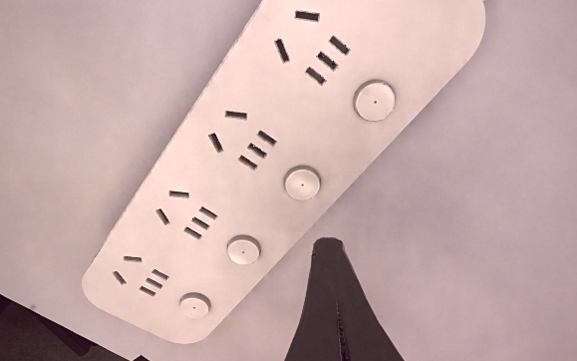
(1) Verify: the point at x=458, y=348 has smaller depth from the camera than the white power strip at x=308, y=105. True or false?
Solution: False
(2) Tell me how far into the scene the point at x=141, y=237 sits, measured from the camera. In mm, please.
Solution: 159 mm
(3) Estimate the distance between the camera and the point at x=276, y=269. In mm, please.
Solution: 206 mm
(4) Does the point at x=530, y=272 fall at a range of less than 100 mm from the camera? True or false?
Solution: False
